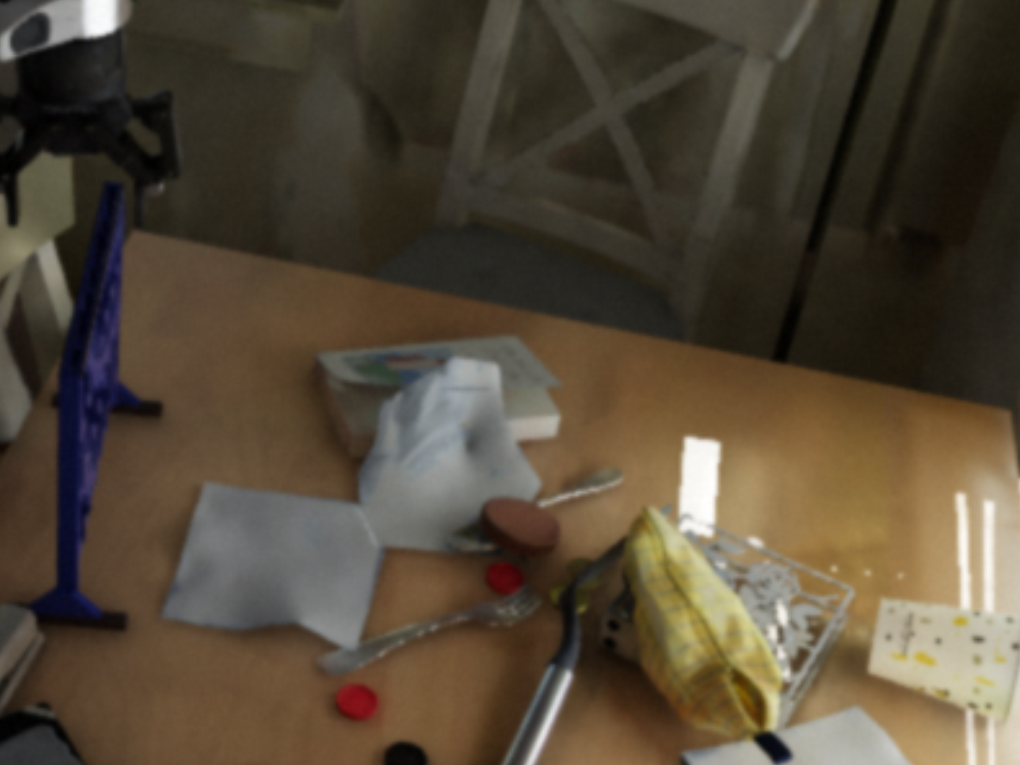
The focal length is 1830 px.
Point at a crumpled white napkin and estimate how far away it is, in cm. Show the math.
Position in the image: (411, 458)
Edges: (372, 447), (526, 461)
Span in the image = √((526 - 372)² + (461 - 447)²) = 155 px
True span ≈ 13.8 cm
Distance = focal length · true span / span in the image = 1830 · 13.8 / 155 = 162.9 cm
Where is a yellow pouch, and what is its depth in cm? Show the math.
Position in the image: (701, 668)
Edges: (627, 532), (767, 756)
Span in the image = √((767 - 627)² + (756 - 532)²) = 264 px
True span ≈ 20.1 cm
Distance = focal length · true span / span in the image = 1830 · 20.1 / 264 = 139.3 cm
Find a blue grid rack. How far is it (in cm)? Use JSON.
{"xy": [81, 386], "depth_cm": 130.1}
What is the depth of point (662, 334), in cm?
226.9
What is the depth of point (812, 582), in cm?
154.9
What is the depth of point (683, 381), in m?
1.761
